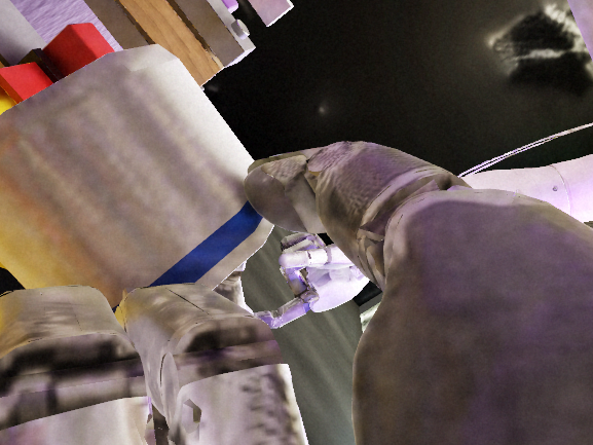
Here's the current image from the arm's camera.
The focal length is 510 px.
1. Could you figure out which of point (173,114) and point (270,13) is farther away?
point (270,13)
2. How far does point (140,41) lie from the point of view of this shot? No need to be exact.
20 centimetres
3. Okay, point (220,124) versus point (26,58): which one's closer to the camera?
point (220,124)
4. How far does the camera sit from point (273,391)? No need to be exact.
7 centimetres
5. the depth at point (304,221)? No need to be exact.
12 centimetres
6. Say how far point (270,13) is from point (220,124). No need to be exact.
25 centimetres
